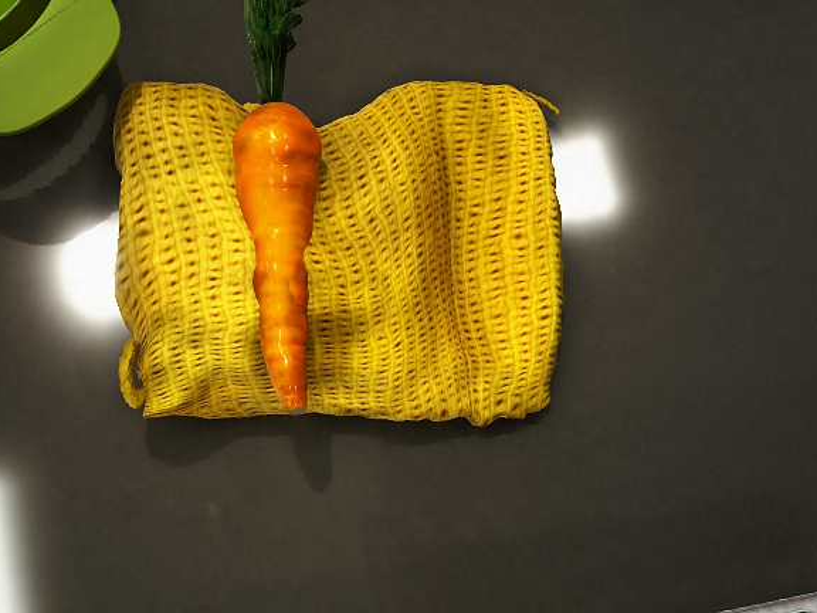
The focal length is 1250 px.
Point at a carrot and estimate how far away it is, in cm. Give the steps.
Location: (278, 159)
Opposite edges: (240, 207), (314, 207)
Size in the image = 314 − 240 = 74 px
Actual size ≈ 3.2 cm
Distance from the camera = focal length × actual size ÷ size in the image = 1250 × 3.2 ÷ 74 = 54.1 cm
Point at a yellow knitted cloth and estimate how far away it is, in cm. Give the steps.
Location: (448, 327)
Opposite edges: (432, 421), (435, 82)
Size in the image = √((435 − 432)² + (421 − 82)²) = 339 px
Actual size ≈ 17.2 cm
Distance from the camera = focal length × actual size ÷ size in the image = 1250 × 17.2 ÷ 339 = 63.4 cm
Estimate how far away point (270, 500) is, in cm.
57.9
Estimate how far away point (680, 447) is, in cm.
62.5
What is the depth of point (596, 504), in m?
0.609
